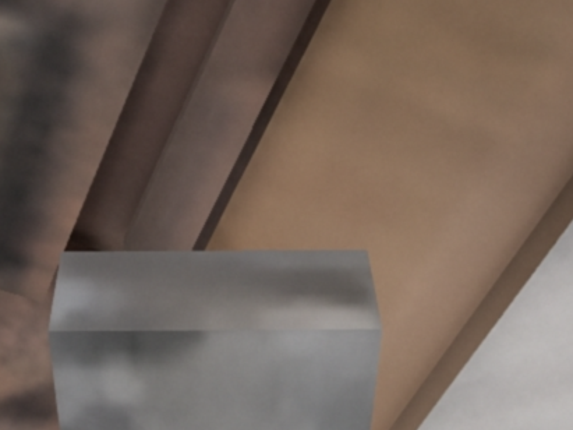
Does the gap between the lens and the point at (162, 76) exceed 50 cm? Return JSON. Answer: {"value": false}
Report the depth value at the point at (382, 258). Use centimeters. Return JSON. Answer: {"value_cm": 31.5}
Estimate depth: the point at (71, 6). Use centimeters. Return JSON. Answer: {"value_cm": 23.2}
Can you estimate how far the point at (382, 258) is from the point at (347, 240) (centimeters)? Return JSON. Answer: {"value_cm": 1.2}
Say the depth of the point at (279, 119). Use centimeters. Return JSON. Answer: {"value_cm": 28.6}
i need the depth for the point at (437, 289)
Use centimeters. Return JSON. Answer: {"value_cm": 32.3}
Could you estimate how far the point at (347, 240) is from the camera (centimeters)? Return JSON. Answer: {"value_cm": 31.1}
